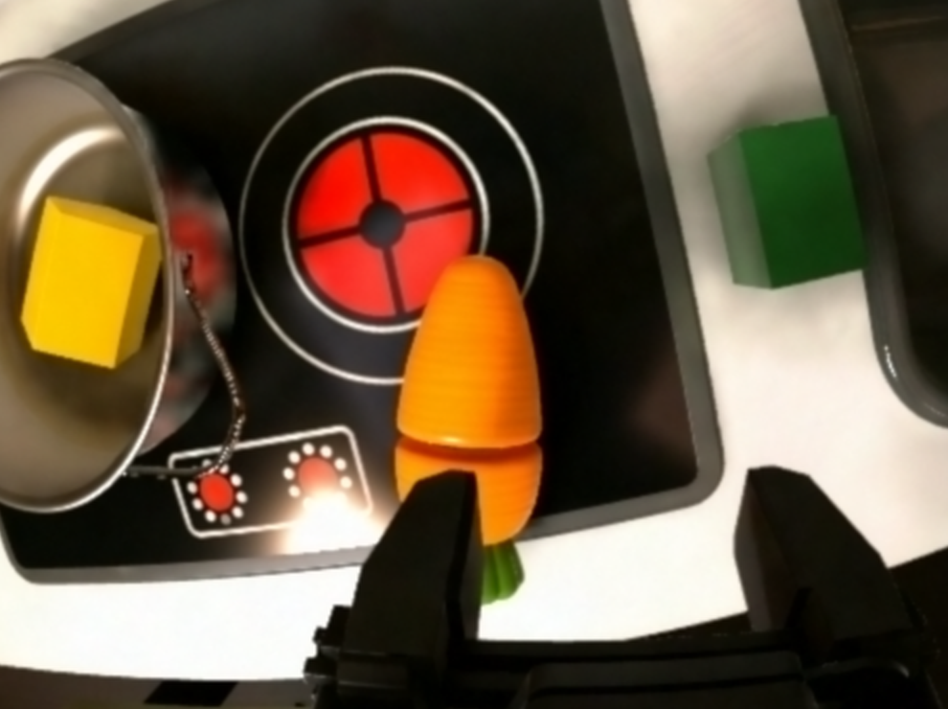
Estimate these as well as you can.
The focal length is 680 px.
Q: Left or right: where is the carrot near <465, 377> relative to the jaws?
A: left
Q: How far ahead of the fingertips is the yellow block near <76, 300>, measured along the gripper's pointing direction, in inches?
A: 1.4
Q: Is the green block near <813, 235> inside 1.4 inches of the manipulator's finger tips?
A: no
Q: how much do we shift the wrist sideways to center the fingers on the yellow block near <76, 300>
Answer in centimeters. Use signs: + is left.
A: +14.1
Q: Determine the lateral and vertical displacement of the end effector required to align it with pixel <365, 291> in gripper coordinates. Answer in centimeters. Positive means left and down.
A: +6.6, -1.5
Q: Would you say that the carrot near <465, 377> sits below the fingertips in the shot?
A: no
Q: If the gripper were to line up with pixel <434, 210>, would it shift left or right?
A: left
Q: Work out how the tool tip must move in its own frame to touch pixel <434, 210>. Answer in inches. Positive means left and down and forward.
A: +1.8, -1.4, +3.0
